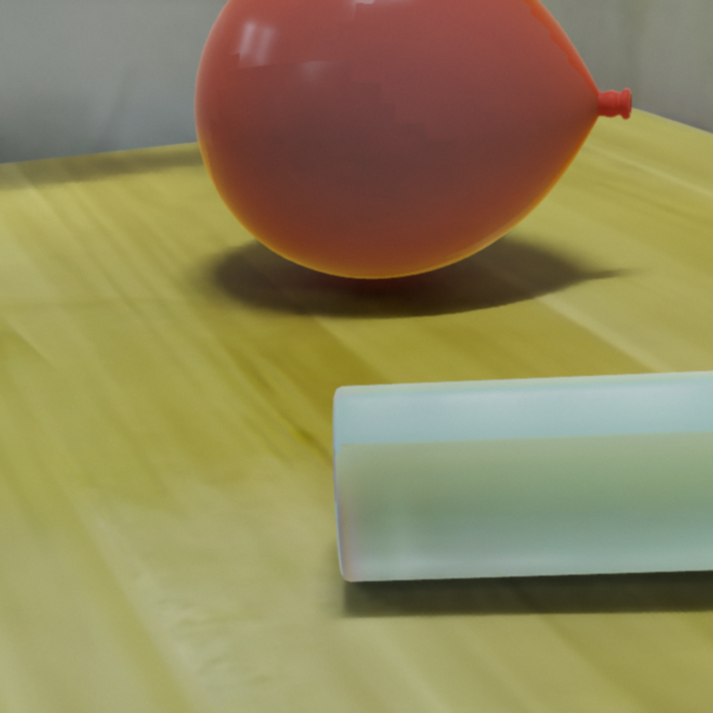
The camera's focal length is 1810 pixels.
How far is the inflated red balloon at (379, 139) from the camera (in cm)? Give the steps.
Actual size ~ 14.3 cm
Edges: (197, 139), (586, 139)
Apparent size = 586 - 197 = 389 px
Depth = focal length * actual size / apparent size = 1810 * 14.3 / 389 = 66.5 cm
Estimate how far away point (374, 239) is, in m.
0.652
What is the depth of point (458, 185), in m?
0.639
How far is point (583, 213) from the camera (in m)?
0.784
